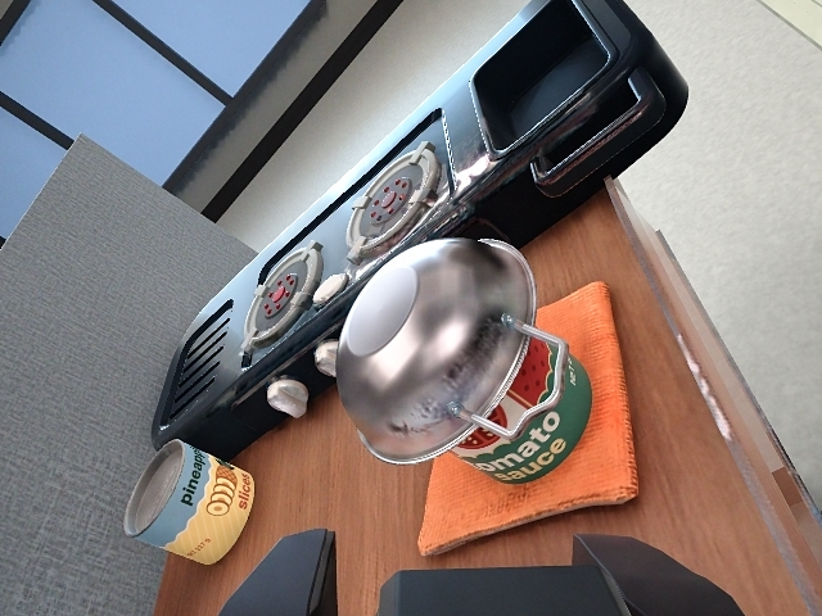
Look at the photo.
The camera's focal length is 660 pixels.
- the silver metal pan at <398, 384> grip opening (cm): 7.9
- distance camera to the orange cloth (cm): 29.3
